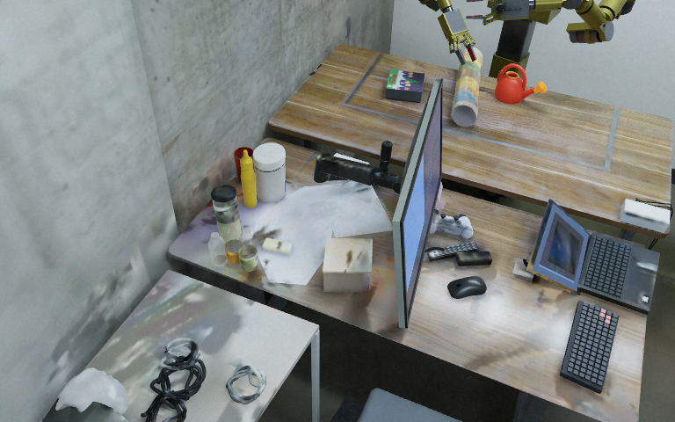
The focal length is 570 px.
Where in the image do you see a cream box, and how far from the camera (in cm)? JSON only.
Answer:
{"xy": [356, 249], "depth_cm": 169.0}

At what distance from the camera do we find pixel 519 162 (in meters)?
2.09

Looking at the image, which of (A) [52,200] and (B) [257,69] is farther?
(B) [257,69]

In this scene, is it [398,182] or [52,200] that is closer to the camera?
[52,200]

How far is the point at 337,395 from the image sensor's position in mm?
2344

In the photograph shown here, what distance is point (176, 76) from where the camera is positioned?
1.63 meters

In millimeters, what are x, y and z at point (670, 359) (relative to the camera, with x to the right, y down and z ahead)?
(1469, 654, 2501)

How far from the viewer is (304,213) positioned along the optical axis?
1.94m

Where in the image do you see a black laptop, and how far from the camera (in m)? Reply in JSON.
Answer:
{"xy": [591, 255], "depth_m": 1.809}

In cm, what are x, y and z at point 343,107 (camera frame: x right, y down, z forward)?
(2.3, -42.4, 232.5)

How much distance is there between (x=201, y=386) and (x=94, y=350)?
38.9 cm

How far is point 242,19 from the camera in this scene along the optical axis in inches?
73.60

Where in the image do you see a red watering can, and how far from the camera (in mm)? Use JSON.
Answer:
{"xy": [504, 93], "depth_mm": 2349}

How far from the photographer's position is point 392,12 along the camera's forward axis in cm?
337.5

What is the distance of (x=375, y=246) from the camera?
1.84 metres

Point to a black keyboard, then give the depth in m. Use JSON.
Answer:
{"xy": [587, 336], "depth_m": 1.587}

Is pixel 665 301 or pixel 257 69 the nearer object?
pixel 257 69

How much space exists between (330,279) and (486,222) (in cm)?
61.6

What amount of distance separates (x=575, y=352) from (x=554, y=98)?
4.137 feet

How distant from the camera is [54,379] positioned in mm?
1521

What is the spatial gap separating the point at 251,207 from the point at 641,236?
221.8cm
